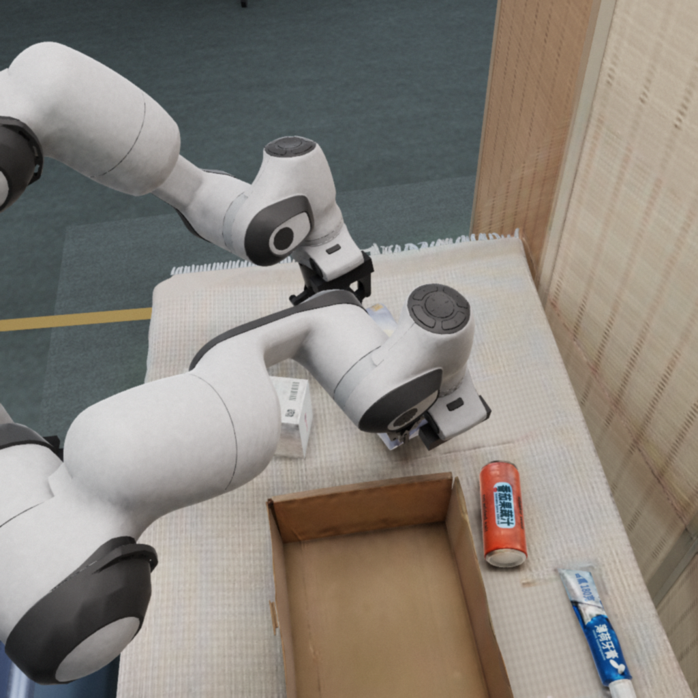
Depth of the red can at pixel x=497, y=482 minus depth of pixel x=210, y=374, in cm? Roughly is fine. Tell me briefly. 44 centimeters behind.
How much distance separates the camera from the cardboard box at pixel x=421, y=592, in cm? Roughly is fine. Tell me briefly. It's roughly 103 centimeters from the lens.
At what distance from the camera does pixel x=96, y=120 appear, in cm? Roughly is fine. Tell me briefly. Roughly 73 centimeters.
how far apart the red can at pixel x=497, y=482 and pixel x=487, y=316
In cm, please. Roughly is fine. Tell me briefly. approx 38 centimeters
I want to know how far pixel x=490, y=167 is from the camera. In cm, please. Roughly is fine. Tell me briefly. About 171 centimeters from the camera.
